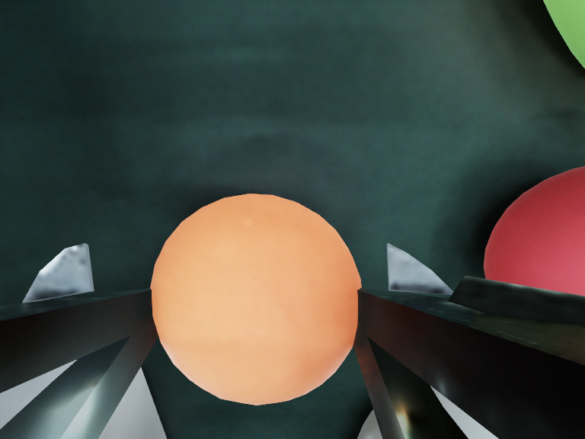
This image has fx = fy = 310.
Between the spot at (407, 358) and the spot at (558, 6), the one that comes first in depth is the spot at (407, 358).
The real-world distance between the orange fruit located at (250, 297) and the spot at (570, 249) is approximately 7.5 centimeters.
The depth of the spot at (581, 58) is 7.5 centimeters.
Between the spot at (407, 358) and the spot at (338, 354), the distance is 2.5 centimeters.
From the lens, the orange fruit located at (250, 297) is about 6.1 centimeters away.
